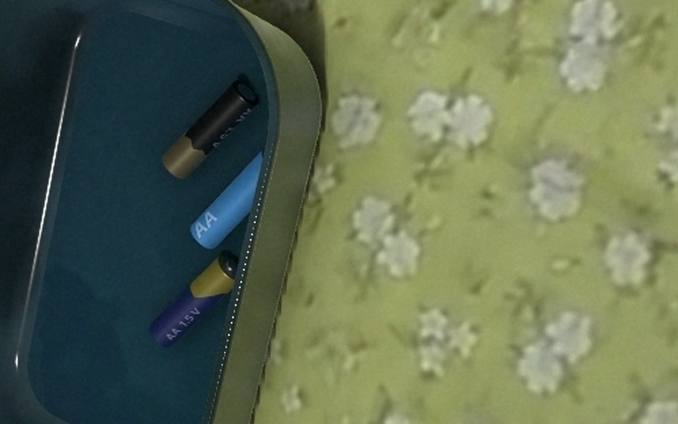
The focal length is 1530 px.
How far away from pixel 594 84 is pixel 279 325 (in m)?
0.167

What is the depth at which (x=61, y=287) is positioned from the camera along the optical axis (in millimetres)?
702

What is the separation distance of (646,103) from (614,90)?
0.013m

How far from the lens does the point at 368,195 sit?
24.40 inches

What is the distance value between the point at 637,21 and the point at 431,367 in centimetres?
15.5

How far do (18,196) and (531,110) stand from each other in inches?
9.67

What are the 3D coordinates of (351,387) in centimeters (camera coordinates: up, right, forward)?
(-7.2, 0.5, 63.0)

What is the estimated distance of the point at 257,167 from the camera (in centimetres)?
62.8

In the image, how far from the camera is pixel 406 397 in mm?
617

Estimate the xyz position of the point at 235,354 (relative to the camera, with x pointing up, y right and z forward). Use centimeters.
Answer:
(-5.6, -4.0, 59.9)

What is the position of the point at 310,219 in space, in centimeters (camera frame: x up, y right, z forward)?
(-0.3, -1.2, 63.4)

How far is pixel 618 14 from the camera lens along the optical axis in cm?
56.7

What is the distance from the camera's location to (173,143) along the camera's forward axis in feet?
2.182

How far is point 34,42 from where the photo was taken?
0.674m

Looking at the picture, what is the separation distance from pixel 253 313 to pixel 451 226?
3.35 inches

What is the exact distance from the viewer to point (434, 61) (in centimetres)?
60.3

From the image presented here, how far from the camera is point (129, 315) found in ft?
2.241

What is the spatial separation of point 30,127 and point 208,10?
10.9 cm
